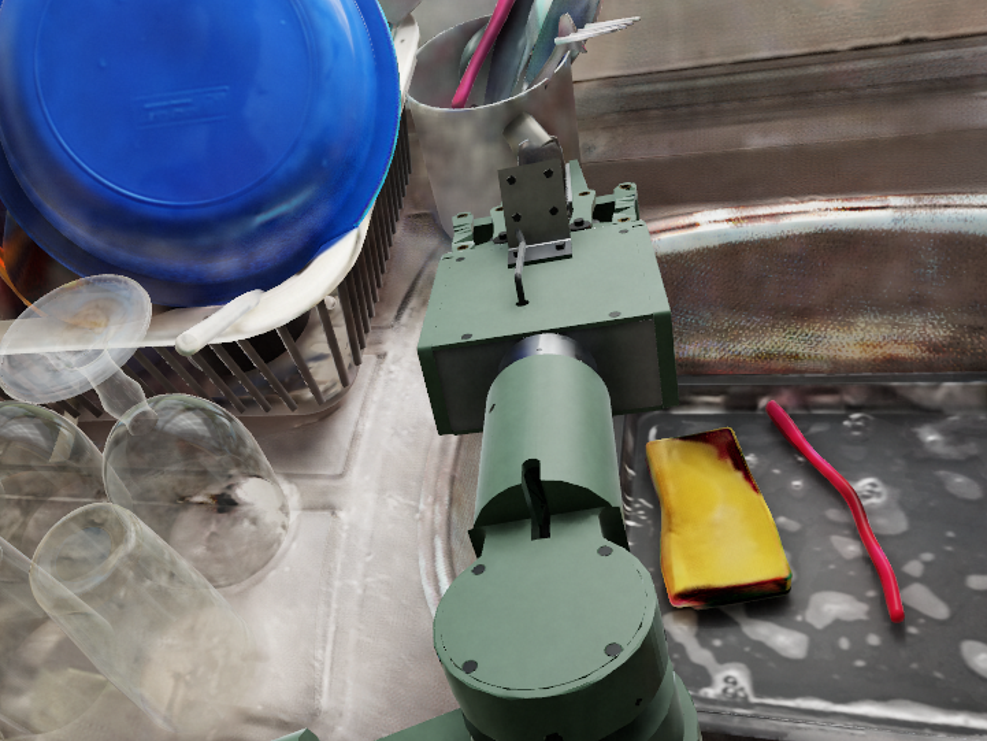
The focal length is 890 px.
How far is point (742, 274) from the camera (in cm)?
57.2
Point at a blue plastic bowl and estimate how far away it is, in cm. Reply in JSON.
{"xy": [106, 49], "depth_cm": 39.8}
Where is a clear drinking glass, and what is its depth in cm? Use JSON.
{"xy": [240, 501], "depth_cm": 44.0}
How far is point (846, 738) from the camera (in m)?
0.419
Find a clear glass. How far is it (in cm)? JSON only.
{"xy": [207, 671], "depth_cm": 40.6}
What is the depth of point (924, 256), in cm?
53.5
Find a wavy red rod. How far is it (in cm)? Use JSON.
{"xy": [883, 564], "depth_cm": 47.9}
